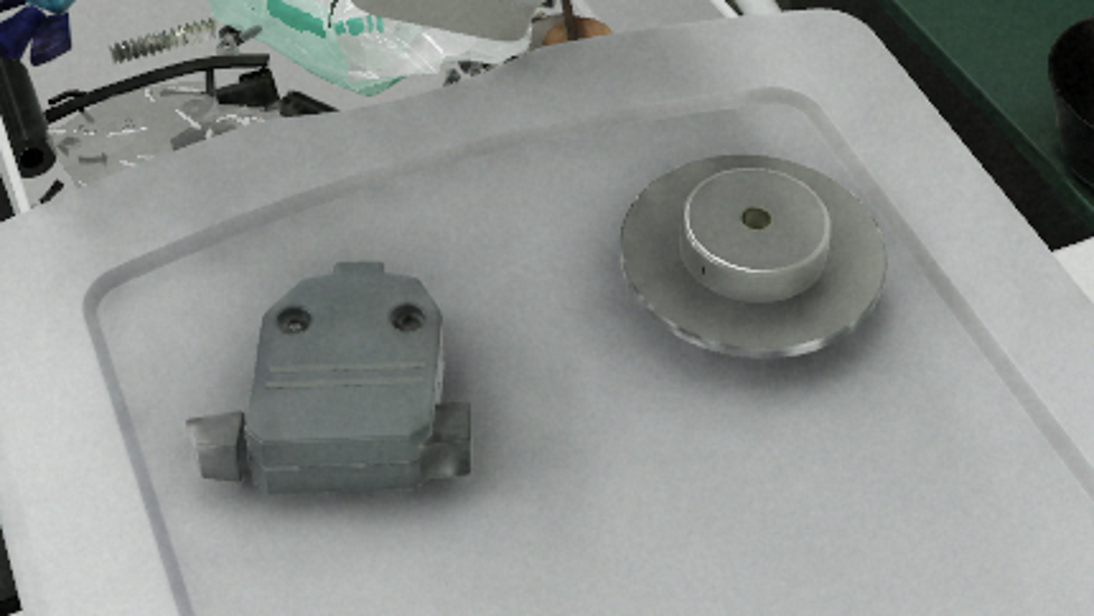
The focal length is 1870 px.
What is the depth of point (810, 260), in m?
0.302
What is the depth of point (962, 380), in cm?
30.5
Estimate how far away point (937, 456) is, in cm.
29.5
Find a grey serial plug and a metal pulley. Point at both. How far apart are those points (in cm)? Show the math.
Grey serial plug: at (332, 393), depth ≈ 28.4 cm
Metal pulley: at (769, 230), depth ≈ 30.6 cm
Offset across the image ≈ 7.4 cm
Depth offset = 30.6 - 28.4 = 2.2 cm
Total distance = √(offset across the image² + depth offset²) = √(7.4² + 2.2²) = 7.7 cm
